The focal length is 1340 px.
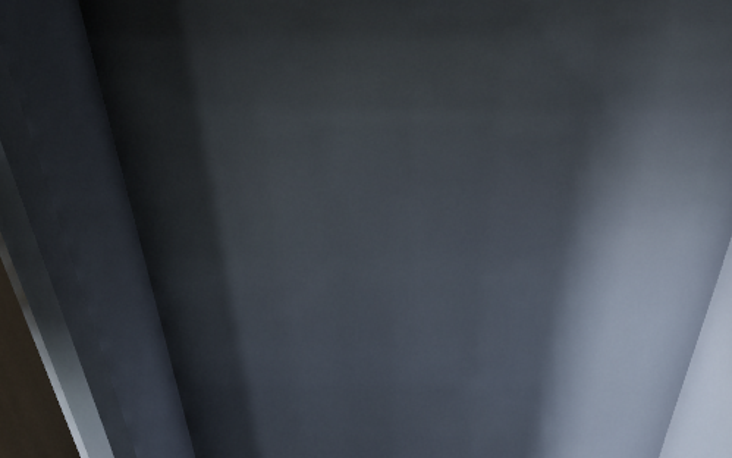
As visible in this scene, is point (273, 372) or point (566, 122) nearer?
point (566, 122)

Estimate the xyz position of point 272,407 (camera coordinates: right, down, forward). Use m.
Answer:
(-0.007, 0.014, 0.103)

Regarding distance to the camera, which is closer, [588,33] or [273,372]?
[588,33]

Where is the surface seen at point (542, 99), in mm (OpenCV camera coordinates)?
(10, -7, 75)

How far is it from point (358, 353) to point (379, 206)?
0.056ft

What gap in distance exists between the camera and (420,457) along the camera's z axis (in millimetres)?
108

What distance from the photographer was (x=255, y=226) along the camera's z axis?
0.278 feet

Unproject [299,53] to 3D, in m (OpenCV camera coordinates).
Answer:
(-0.004, -0.009, 0.073)

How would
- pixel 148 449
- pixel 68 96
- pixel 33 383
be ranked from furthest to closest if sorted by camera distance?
pixel 33 383, pixel 148 449, pixel 68 96

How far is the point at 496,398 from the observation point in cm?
10.1

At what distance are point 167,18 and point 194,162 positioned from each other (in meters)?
0.012

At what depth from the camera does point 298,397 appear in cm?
10.1

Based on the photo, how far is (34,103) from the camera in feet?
0.203

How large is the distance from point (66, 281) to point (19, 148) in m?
0.010

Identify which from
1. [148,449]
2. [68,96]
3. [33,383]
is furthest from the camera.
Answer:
[33,383]

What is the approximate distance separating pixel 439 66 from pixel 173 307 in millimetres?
29

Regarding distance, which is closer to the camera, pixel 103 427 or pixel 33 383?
pixel 103 427

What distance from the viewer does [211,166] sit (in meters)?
0.080

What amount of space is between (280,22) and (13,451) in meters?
0.546

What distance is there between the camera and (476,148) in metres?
0.078

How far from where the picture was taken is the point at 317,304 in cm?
9.1

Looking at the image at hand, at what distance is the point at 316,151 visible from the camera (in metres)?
0.079
